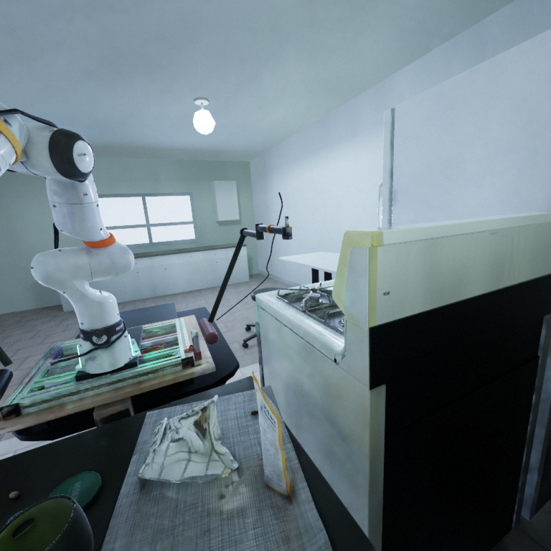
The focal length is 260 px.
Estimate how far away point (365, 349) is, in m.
0.50
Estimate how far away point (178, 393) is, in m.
0.98
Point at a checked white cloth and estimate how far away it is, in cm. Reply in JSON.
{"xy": [196, 455], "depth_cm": 49.1}
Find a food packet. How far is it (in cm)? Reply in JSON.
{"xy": [278, 484], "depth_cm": 45.1}
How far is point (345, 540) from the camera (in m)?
0.39
